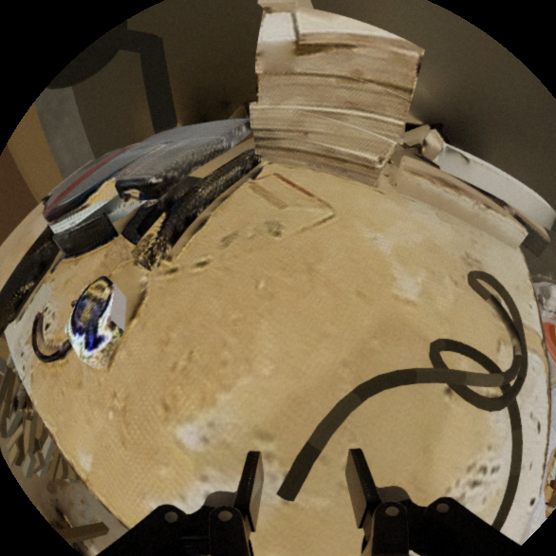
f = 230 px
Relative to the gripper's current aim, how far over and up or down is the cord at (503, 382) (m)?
Shift it 0.140m right and 0.025m up.

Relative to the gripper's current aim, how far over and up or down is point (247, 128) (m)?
Shift it 0.074m left and 0.316m up.

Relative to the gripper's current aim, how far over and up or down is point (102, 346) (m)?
Shift it 0.150m left and 0.046m up.

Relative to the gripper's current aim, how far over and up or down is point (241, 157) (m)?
Shift it 0.077m left and 0.262m up.

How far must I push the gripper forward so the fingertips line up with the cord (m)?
0.010m forward.

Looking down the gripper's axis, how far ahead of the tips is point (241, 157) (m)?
Around 0.178m to go.

